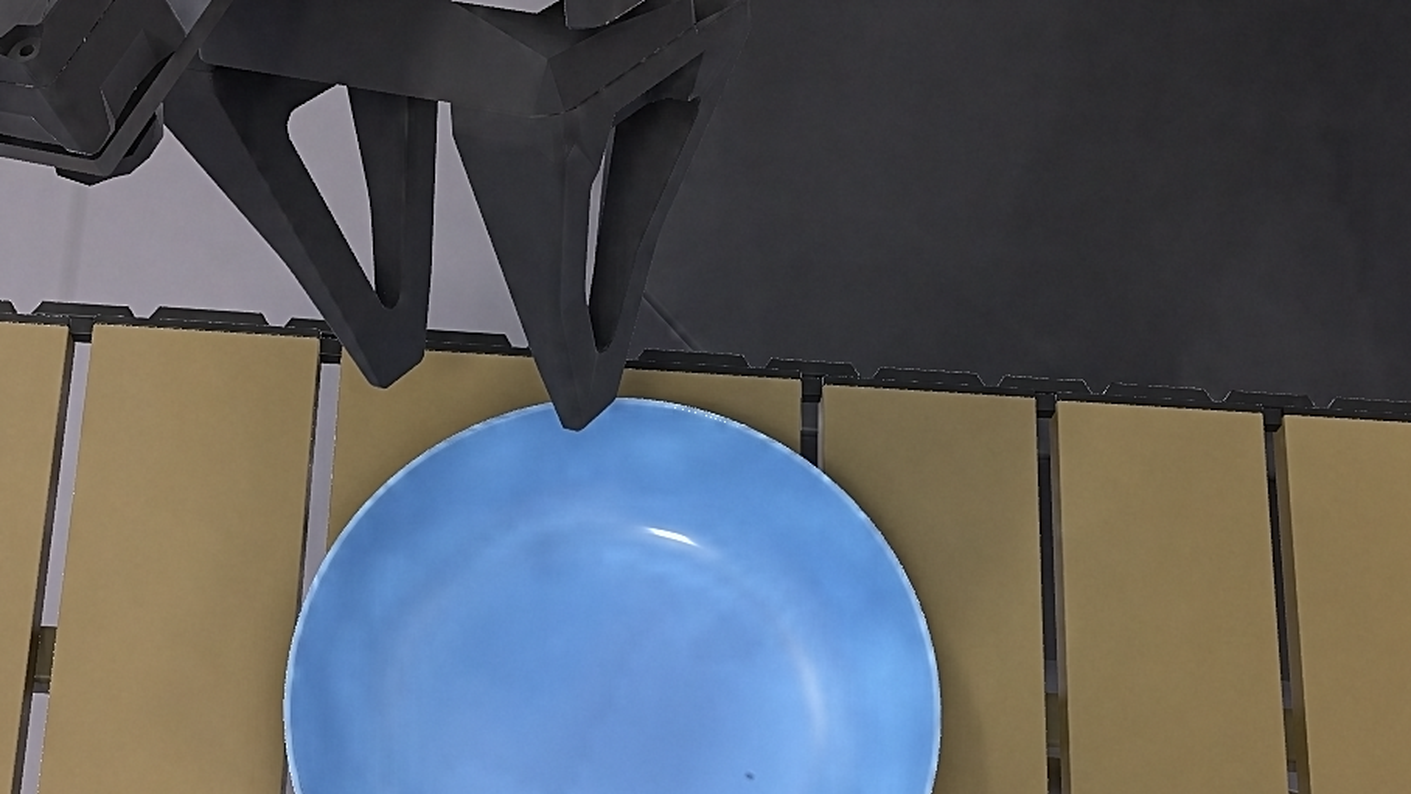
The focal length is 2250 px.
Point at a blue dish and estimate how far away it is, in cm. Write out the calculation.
Pixel: (734, 754)
Edge pixels: (284, 713), (941, 713)
Span in pixels = 941 − 284 = 657 px
Real span ≈ 13.4 cm
Depth = focal length × real span ÷ span in pixels = 2250 × 13.4 ÷ 657 = 45.9 cm
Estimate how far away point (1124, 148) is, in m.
0.790
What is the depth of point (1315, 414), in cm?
53.5
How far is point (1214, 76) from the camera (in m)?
0.804
